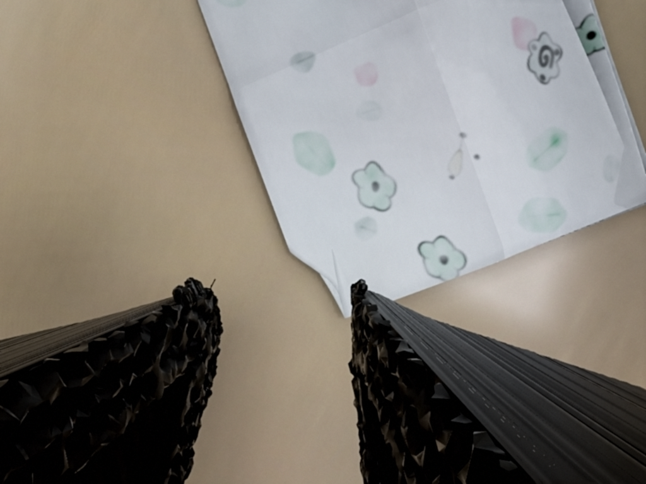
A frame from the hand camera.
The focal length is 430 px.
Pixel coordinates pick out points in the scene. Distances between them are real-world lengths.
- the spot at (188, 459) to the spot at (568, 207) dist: 15.3cm
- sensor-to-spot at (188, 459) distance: 7.8cm
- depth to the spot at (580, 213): 16.1cm
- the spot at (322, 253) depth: 16.1cm
